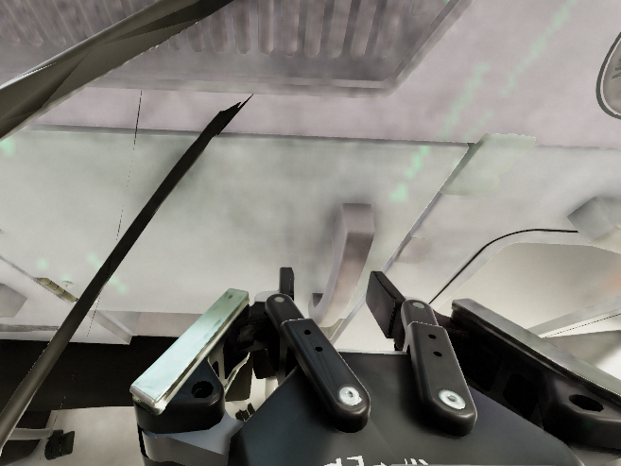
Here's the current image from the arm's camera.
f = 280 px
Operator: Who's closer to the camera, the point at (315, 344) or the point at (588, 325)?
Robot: point at (315, 344)
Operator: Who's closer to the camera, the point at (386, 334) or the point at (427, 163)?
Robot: point at (427, 163)
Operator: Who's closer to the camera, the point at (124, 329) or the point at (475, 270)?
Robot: point at (475, 270)
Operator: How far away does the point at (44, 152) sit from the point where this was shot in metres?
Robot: 0.097
